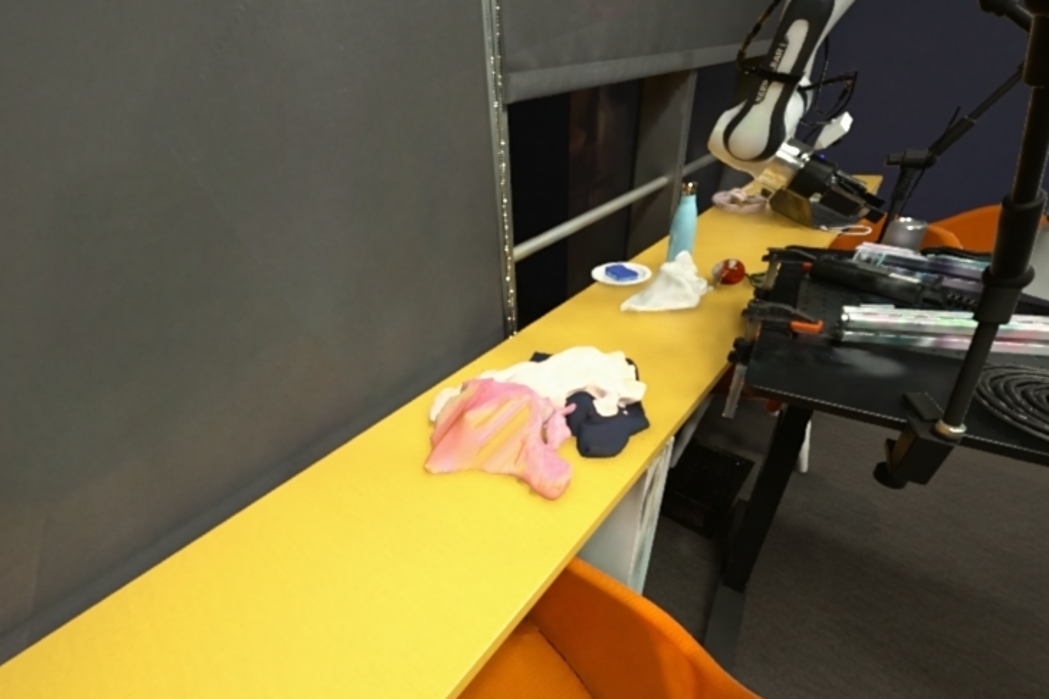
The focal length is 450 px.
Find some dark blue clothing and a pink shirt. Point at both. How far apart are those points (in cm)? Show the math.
Dark blue clothing: at (592, 426), depth: about 79.0 cm
Pink shirt: at (493, 425), depth: about 76.6 cm
Gap across the image: about 17.8 cm
Depth gap = 79.0 - 76.6 = 2.4 cm
Distance = sqrt(gap across the image^2 + depth gap^2) = sqrt(17.8^2 + 2.4^2) = 18.0 cm
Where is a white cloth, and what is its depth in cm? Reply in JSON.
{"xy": [684, 291], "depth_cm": 115.6}
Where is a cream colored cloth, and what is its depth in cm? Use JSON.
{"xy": [585, 376], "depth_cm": 82.8}
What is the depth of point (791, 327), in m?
0.705
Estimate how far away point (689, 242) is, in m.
1.285
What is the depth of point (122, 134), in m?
0.536
